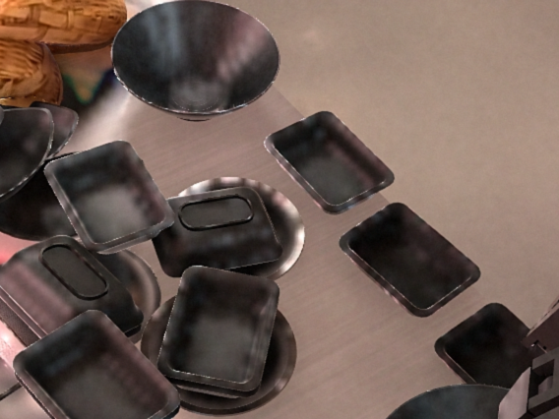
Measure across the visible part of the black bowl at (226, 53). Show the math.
Real size ≈ 13.6 cm
Opposite edges: (111, 60), (280, 60)
Size in pixels = 280 - 111 = 169 px
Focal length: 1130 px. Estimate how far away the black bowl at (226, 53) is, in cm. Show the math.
Distance from the camera = focal length · real size / size in pixels = 1130 · 13.6 / 169 = 90.9 cm
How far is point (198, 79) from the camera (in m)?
0.96
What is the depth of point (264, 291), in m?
0.79
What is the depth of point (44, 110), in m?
0.84
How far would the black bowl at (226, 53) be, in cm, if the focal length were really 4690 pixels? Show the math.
Distance from the camera = focal length · real size / size in pixels = 4690 · 13.6 / 169 = 377.4 cm
